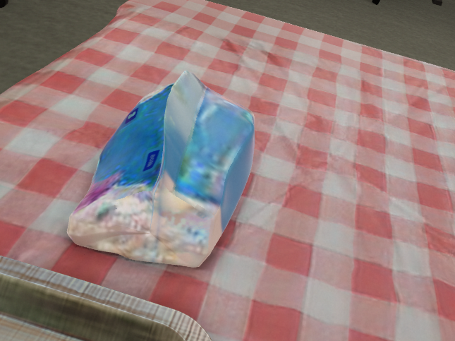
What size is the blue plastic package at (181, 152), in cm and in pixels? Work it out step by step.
Actual size: about 13.8 cm
Opposite edges: (129, 259), (212, 90)
Apparent size = sqrt((212 - 129)^2 + (259 - 90)^2) = 188 px
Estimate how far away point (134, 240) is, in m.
0.310
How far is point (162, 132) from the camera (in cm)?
34.9
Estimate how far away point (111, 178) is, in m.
0.329
